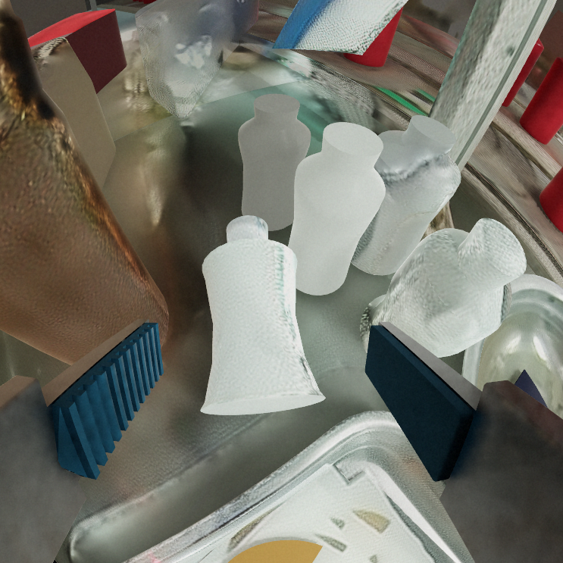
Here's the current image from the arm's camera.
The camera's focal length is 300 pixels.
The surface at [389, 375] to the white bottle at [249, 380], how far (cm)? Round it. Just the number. 6
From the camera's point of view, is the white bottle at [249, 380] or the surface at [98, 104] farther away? surface at [98, 104]
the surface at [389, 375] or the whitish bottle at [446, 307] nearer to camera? surface at [389, 375]
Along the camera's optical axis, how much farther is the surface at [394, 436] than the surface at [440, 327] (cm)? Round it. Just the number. 2
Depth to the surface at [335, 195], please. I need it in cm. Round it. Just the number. 13
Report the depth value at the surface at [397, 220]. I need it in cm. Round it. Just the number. 16
